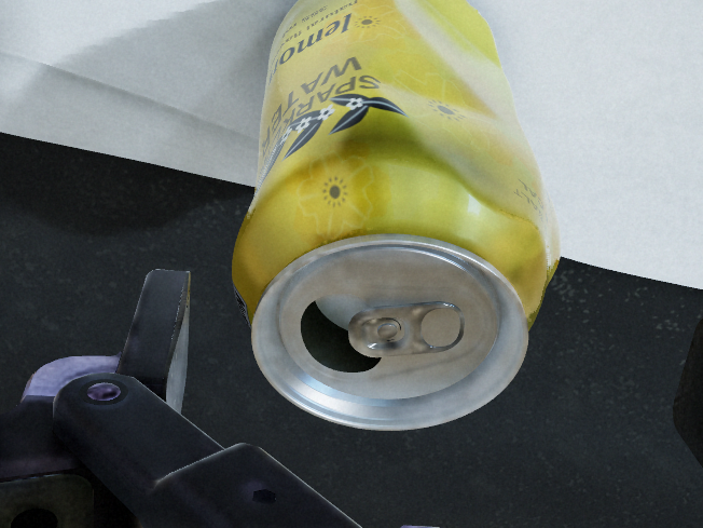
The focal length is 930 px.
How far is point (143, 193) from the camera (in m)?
0.310
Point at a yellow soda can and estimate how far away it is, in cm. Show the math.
Location: (376, 86)
Endpoints: (256, 174), (560, 230)
Size in the image = √((560 − 256)² + (230 − 174)²) = 309 px
Real size ≈ 6.6 cm
Depth = focal length × real size / size in the image = 930 × 6.6 / 309 = 19.9 cm
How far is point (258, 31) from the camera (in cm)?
27.3
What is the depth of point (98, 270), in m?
0.324
